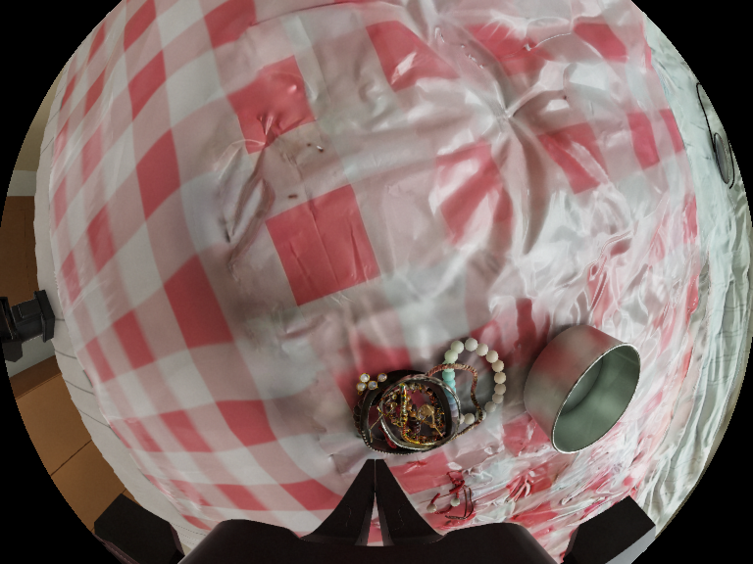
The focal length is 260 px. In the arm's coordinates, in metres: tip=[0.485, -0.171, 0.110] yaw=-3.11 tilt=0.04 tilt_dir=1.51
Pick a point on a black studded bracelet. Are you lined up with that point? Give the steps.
Black studded bracelet: pixel (364, 420)
Going straight down, the gripper lands at: (375, 399)
Error right in the image ≈ -0.008 m
Error up in the image ≈ -0.015 m
Image right, in the arm's axes = (cos(yaw), sin(yaw)) = (cos(-3.11), sin(-3.11)) = (-1.000, -0.032)
Image up, in the arm's axes = (-sin(yaw), cos(yaw)) = (0.032, -1.000)
Move = error right · image right + error up · image up = -0.008 · (-1.000, -0.032) + (-0.015) · (0.032, -1.000) = (0.008, 0.015) m
Goal = tip + move = (0.485, -0.171) + (0.008, 0.015) = (0.493, -0.156) m
Length of the move = √(0.008² + 0.015²) = 0.017 m
Lined up (within 0.02 m)? 0.017 < 0.02, so yes
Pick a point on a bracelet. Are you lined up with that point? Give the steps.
Bracelet: pixel (435, 435)
Going straight down, the gripper lands at: (375, 399)
Error right in the image ≈ 0.048 m
Error up in the image ≈ -0.037 m
Image right, in the arm's axes = (cos(yaw), sin(yaw)) = (cos(-3.11), sin(-3.11)) = (-1.000, -0.032)
Image up, in the arm's axes = (-sin(yaw), cos(yaw)) = (0.032, -1.000)
Move = error right · image right + error up · image up = 0.048 · (-1.000, -0.032) + (-0.037) · (0.032, -1.000) = (-0.049, 0.035) m
Goal = tip + move = (0.485, -0.171) + (-0.049, 0.035) = (0.436, -0.136) m
Length of the move = √((-0.049)² + 0.035²) = 0.060 m
Lined up (within 0.02 m)? 0.060 ≥ 0.02, so no
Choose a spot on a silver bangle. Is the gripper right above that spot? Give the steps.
Silver bangle: pixel (396, 442)
Going straight down, the gripper lands at: (375, 399)
Error right in the image ≈ 0.016 m
Error up in the image ≈ -0.035 m
Image right, in the arm's axes = (cos(yaw), sin(yaw)) = (cos(-3.11), sin(-3.11)) = (-1.000, -0.032)
Image up, in the arm's axes = (-sin(yaw), cos(yaw)) = (0.032, -1.000)
Move = error right · image right + error up · image up = 0.016 · (-1.000, -0.032) + (-0.035) · (0.032, -1.000) = (-0.017, 0.034) m
Goal = tip + move = (0.485, -0.171) + (-0.017, 0.034) = (0.468, -0.137) m
Length of the move = √((-0.017)² + 0.034²) = 0.038 m
Lined up (within 0.02 m)? 0.038 ≥ 0.02, so no
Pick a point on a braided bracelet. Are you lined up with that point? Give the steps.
Braided bracelet: pixel (425, 407)
Going straight down, the gripper lands at: (375, 399)
Error right in the image ≈ 0.035 m
Error up in the image ≈ -0.004 m
Image right, in the arm's axes = (cos(yaw), sin(yaw)) = (cos(-3.11), sin(-3.11)) = (-1.000, -0.032)
Image up, in the arm's axes = (-sin(yaw), cos(yaw)) = (0.032, -1.000)
Move = error right · image right + error up · image up = 0.035 · (-1.000, -0.032) + (-0.004) · (0.032, -1.000) = (-0.035, 0.003) m
Goal = tip + move = (0.485, -0.171) + (-0.035, 0.003) = (0.450, -0.168) m
Length of the move = √((-0.035)² + 0.003²) = 0.035 m
Lined up (within 0.02 m)? 0.035 ≥ 0.02, so no
